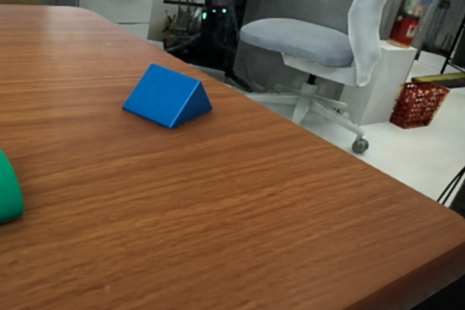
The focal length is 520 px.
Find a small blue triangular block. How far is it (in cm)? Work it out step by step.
Pixel: (188, 94)
Opposite edges: (136, 84), (204, 112)
Apparent size = √((204 − 136)² + (112 − 84)²) = 74 px
True size ≈ 3.7 cm
Distance = focal length × true size / apparent size = 520 × 3.7 / 74 = 26.0 cm
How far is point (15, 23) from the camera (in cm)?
34.4
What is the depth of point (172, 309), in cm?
13.7
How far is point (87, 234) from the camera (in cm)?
15.8
